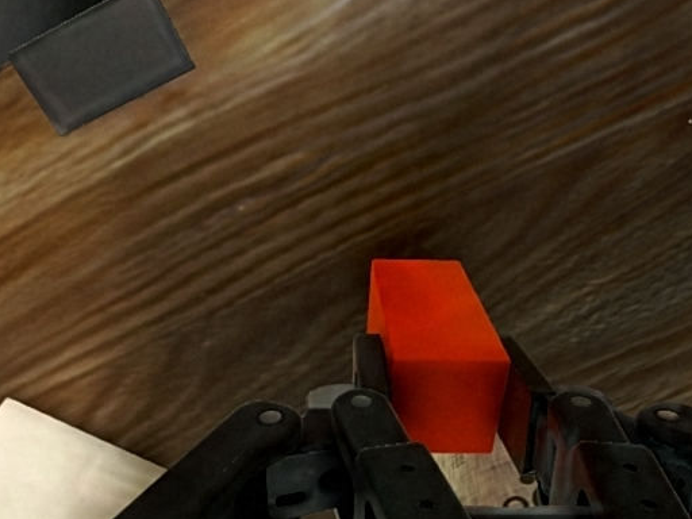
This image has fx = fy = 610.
Between the point at (477, 315) and the point at (164, 214), the lens is nearest to the point at (477, 315).
The Euclidean distance from the point at (523, 219) to the point at (477, 315) measures seven centimetres.
In camera coordinates, the point at (170, 510) has a depth of nine centimetres.
As the crow flies, the point at (456, 381) to the point at (164, 214) is twelve centimetres.
The point at (170, 510) lies at a distance from the point at (650, 495) of about seven centimetres.
The distance from the camera to the point at (523, 219) is twenty-two centimetres.
Between the point at (650, 495) and the point at (456, 381), the greater distance from the camera belongs to the point at (456, 381).
